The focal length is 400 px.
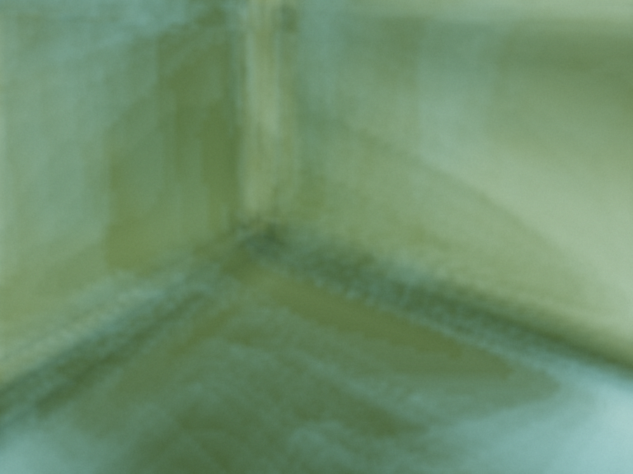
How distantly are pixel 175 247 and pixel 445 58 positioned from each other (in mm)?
118

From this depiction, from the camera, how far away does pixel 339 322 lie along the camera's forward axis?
151 mm

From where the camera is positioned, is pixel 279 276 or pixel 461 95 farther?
pixel 279 276

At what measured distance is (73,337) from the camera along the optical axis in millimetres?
121

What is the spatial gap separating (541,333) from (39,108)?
6.76 inches

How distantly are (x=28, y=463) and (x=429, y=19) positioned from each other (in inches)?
6.60

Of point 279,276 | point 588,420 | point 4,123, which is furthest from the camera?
point 279,276

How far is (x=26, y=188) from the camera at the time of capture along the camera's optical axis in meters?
0.101

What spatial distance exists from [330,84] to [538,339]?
0.123 m

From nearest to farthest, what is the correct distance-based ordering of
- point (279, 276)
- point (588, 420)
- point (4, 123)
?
point (4, 123) → point (588, 420) → point (279, 276)

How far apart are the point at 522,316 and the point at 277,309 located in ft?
0.304

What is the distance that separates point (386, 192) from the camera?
160 mm

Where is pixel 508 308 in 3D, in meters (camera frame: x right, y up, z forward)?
(0.073, -0.027, 0.151)

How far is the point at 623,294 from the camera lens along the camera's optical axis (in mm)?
133

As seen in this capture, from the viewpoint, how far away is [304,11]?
0.149 m

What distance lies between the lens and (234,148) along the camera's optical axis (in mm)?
168

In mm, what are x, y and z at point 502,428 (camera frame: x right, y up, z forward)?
(54, -56, 116)

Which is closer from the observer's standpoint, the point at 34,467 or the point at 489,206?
the point at 34,467

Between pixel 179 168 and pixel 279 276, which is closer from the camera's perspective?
pixel 179 168

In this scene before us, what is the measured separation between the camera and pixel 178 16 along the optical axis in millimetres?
125

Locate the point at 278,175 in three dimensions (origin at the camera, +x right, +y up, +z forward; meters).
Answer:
(-0.017, 0.028, 0.181)

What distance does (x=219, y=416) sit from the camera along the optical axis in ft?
0.364

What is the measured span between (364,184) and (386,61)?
47mm
